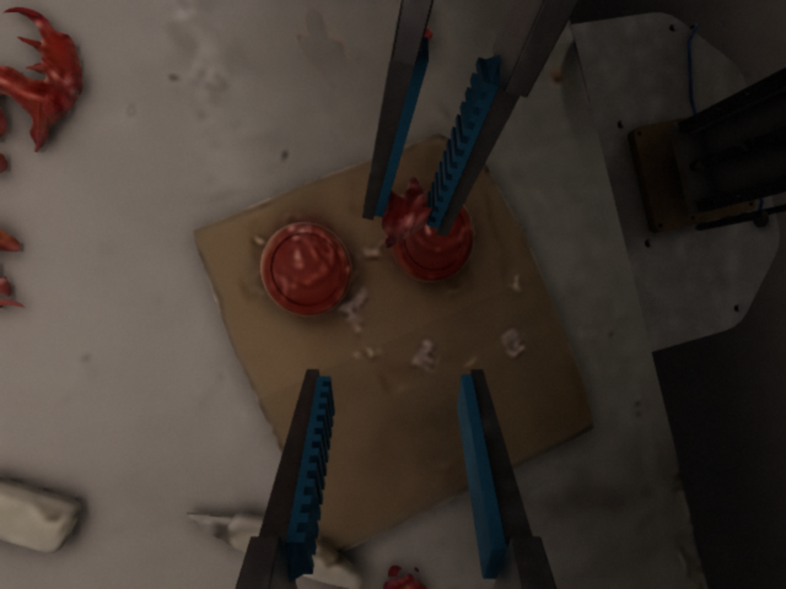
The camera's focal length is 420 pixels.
How far back from the lens is pixel <122, 324>?
Answer: 188 mm
The red cap at pixel <315, 274>: left or right of the hand?
Answer: left
distance left right from fingers to pixel <122, 324>?
Answer: 121 mm left
Which way should I jog the tool to line it up with pixel <246, 59>, left or right?
Answer: left
